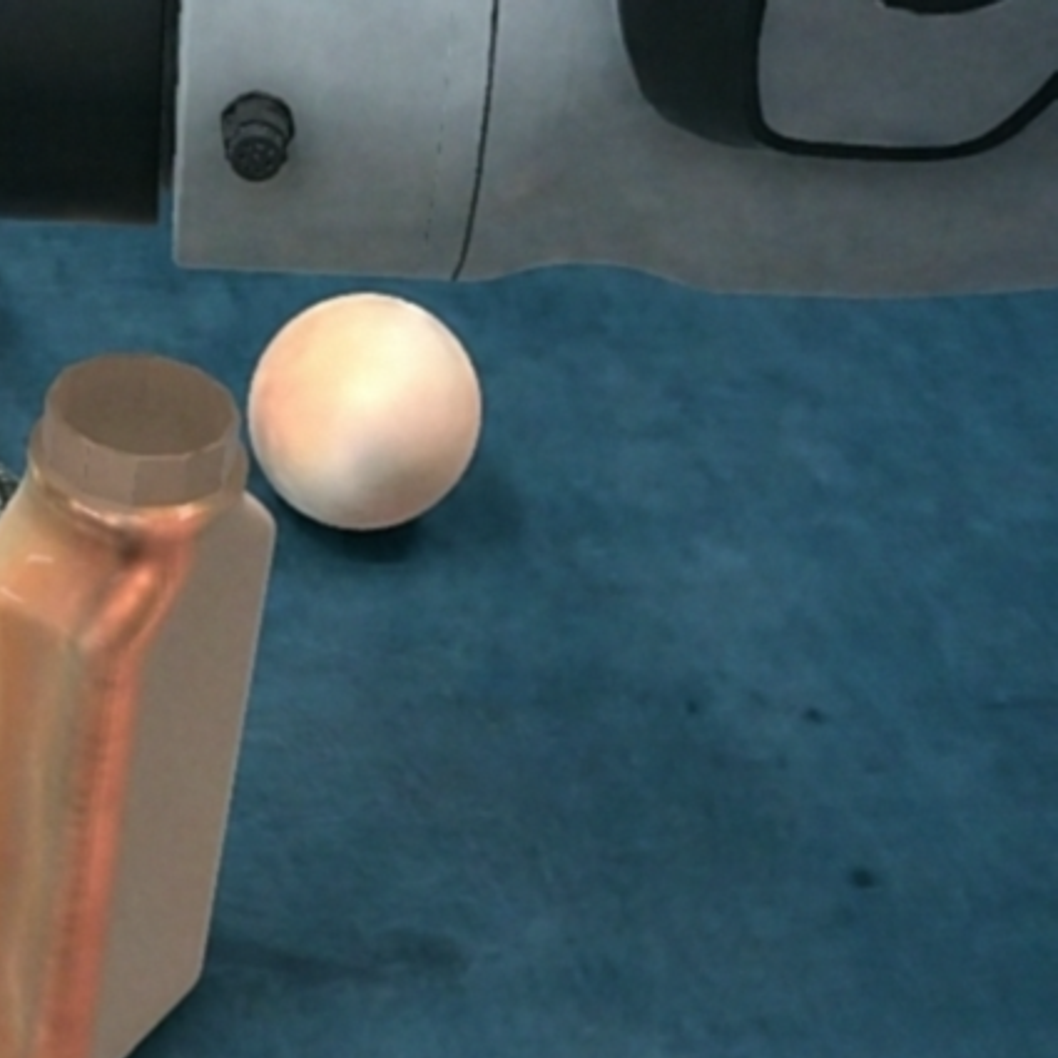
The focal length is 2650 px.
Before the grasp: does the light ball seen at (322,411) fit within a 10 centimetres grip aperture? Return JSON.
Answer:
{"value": true}
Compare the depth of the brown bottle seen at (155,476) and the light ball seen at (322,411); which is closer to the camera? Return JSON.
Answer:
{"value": "brown bottle"}
